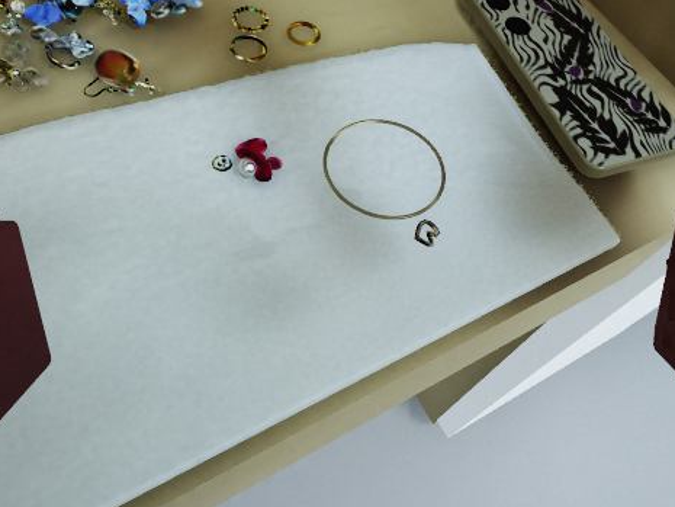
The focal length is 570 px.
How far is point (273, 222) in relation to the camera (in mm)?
262

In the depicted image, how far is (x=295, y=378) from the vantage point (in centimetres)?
22.8

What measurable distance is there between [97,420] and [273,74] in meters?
0.19

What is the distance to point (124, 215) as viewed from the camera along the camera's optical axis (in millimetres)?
254

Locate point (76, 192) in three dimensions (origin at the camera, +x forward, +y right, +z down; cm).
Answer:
(25.7, -11.4, -2.7)

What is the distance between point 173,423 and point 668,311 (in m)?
0.18

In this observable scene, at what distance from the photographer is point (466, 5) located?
37.7 cm

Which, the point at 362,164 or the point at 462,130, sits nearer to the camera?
the point at 362,164

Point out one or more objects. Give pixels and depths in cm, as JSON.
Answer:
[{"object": "phone", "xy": [574, 92], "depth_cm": 33.8}, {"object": "blue earring", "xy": [164, 9], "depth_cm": 31.8}, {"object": "long white rectangular slab", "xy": [148, 363], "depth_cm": 22.3}]

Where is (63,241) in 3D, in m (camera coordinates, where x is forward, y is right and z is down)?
(0.244, -0.113, -0.005)

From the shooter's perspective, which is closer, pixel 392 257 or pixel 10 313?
pixel 10 313

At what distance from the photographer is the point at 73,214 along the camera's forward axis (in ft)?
0.82

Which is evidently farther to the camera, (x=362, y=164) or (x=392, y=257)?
(x=362, y=164)

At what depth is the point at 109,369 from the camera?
22.0 cm

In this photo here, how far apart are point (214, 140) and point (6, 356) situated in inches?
8.67

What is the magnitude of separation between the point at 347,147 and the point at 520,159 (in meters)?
0.09

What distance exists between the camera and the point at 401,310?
24.9cm

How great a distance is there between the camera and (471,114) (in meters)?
0.31
